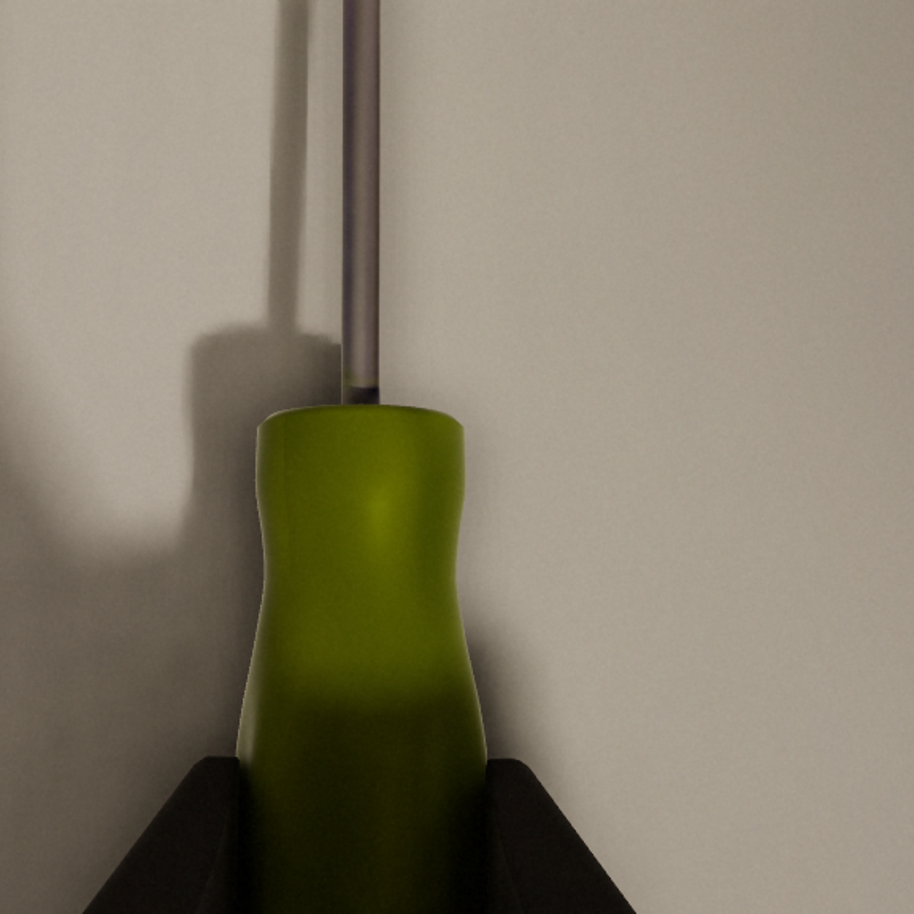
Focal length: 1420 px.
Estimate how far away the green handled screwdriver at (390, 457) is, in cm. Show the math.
Real span: about 1.6 cm
Edges: (255, 457), (464, 457)
Span in pixels = 464 - 255 = 209 px
Depth = focal length * real span / span in pixels = 1420 * 1.6 / 209 = 10.9 cm
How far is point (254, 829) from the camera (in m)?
0.102
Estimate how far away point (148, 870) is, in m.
0.088
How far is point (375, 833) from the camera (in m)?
0.098
